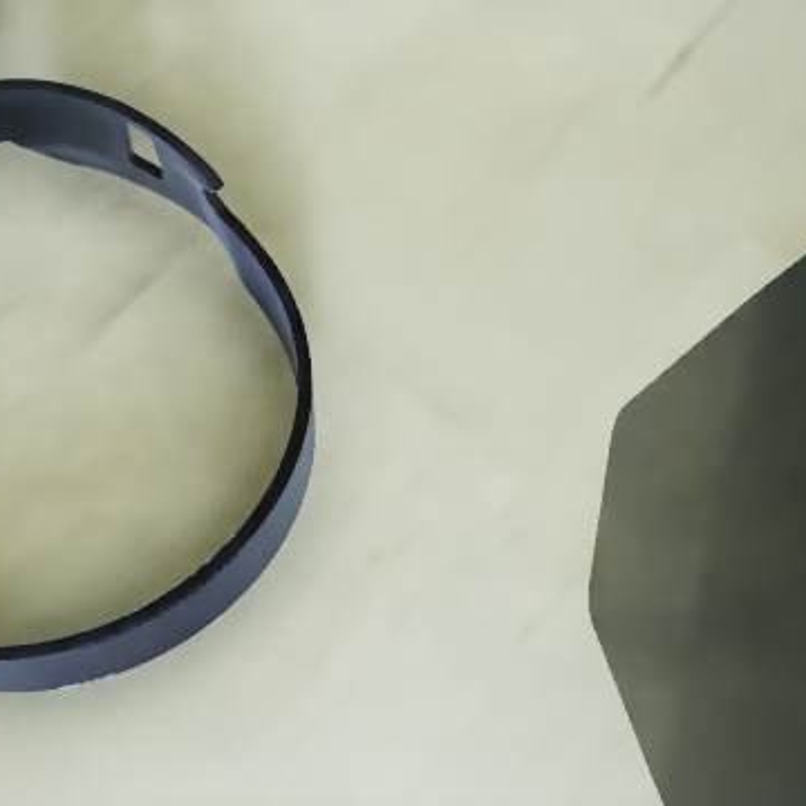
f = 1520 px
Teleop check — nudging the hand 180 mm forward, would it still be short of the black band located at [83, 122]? No
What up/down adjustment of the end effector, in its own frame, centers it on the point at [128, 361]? Down by 35 mm
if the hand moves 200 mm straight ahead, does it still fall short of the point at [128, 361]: No
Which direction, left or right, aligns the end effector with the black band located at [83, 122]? Left
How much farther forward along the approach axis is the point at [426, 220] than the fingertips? 100 mm
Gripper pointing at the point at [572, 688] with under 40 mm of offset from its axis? No
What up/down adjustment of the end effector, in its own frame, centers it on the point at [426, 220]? Down by 24 mm
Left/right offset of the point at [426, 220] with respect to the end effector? Right by 23 mm
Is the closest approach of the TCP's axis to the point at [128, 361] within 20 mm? No
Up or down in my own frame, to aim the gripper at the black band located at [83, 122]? Down
